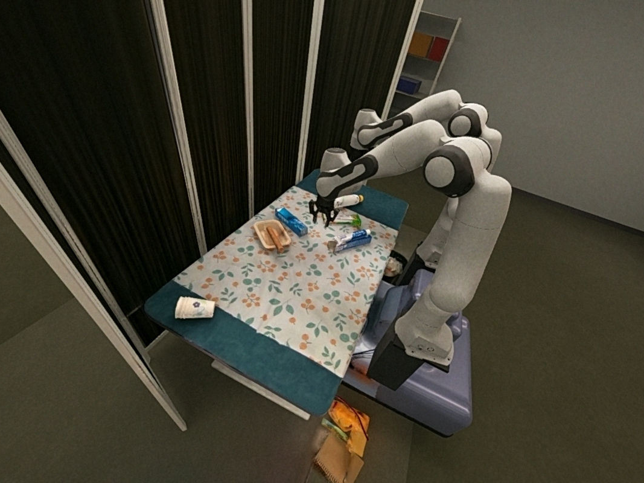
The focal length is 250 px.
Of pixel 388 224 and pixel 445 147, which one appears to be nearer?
pixel 445 147

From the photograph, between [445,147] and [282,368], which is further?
[282,368]

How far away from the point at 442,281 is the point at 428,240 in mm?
624

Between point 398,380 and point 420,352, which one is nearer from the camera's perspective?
point 420,352

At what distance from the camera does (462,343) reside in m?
1.360

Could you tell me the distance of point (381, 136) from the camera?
3.522 ft

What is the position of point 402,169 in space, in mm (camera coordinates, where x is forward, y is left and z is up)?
(694, -223, 199)

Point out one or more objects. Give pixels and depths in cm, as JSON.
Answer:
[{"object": "white cup", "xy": [195, 310], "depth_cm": 83.5}, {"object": "blue toothpaste box", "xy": [332, 244], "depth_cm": 123.5}]

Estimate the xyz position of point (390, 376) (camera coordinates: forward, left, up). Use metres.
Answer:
(1.056, -0.288, -0.568)

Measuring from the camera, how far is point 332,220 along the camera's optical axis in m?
1.086

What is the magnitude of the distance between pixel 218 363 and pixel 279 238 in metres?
0.800

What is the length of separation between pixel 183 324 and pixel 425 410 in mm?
1102

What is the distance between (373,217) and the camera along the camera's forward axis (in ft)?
4.876

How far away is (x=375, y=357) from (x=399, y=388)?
8.57 inches

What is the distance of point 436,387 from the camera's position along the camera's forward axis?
1155 millimetres

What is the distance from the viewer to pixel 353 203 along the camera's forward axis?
1.516 m

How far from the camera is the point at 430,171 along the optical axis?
0.559 meters

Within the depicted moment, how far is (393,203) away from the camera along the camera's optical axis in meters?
1.642
